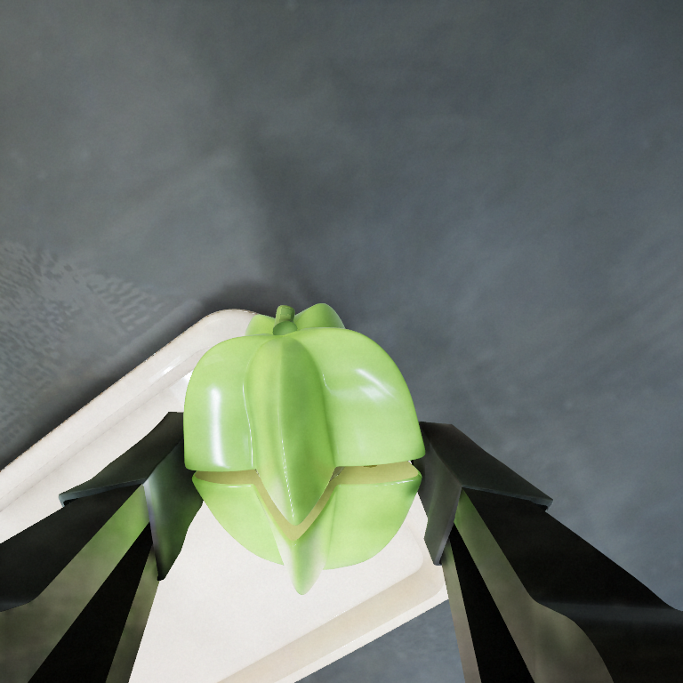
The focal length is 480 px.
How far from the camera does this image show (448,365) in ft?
0.551

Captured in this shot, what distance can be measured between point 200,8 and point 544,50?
0.093 m

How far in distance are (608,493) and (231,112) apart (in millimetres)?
193

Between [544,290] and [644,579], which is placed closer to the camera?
[544,290]

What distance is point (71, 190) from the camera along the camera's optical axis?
145 millimetres

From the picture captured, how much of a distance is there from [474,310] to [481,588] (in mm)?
92

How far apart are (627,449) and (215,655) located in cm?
19.8

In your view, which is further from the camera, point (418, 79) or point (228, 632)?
point (228, 632)

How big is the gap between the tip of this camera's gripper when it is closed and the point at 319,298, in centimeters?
5.3

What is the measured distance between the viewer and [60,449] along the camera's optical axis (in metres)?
0.163

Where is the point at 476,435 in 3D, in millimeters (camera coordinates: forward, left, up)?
(179, -50, -35)

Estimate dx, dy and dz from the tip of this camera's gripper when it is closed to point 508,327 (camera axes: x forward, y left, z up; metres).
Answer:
(0.042, -0.064, 0.028)

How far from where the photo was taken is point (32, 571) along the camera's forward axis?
6.8 cm

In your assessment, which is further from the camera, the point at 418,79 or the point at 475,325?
the point at 475,325

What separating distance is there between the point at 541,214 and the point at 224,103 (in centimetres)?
10.0

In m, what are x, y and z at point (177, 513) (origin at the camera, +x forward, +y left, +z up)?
(0.103, 0.035, -0.037)

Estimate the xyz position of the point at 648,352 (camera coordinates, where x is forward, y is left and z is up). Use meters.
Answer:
(0.167, -0.107, -0.004)

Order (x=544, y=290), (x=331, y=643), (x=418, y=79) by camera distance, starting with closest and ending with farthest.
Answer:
(x=418, y=79) < (x=544, y=290) < (x=331, y=643)

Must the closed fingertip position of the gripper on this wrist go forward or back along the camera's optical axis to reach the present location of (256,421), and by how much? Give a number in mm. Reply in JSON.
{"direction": "back", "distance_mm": 29}

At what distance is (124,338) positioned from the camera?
16.3 cm

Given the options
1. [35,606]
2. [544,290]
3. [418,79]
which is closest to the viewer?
[35,606]

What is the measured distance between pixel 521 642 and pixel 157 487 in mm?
69

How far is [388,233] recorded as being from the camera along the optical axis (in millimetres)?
151

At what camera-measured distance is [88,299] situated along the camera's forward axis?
15.8cm

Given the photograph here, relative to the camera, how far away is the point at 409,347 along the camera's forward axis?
0.165m

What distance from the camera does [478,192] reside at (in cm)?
14.6

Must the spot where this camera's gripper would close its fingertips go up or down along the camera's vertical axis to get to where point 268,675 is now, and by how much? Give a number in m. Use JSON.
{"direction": "down", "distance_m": 0.125}
